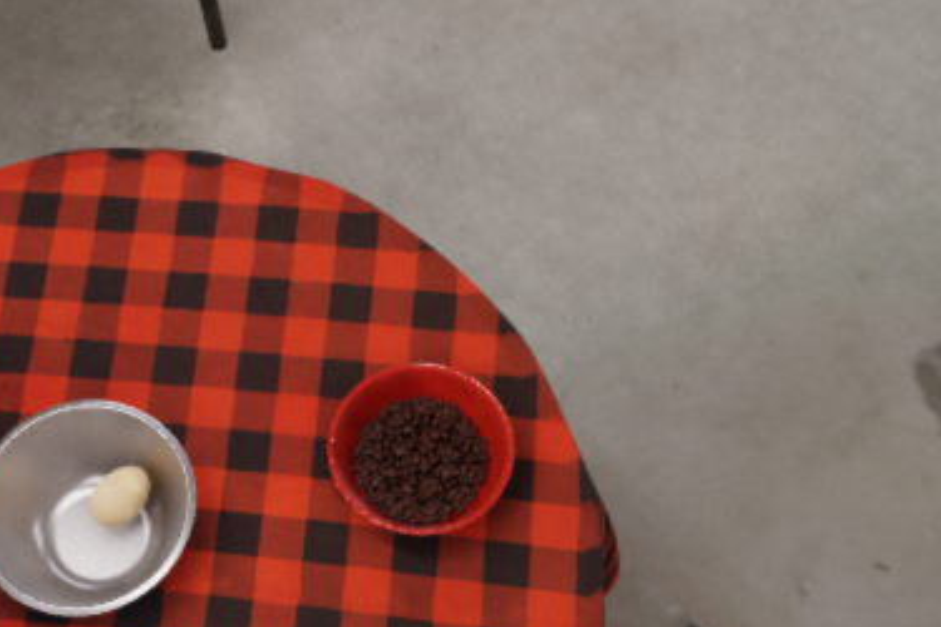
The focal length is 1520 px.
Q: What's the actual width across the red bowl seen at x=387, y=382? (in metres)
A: 0.16 meters.
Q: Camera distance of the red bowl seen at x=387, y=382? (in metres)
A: 1.37 meters.
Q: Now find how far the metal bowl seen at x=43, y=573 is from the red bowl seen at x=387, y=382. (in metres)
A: 0.35 meters.
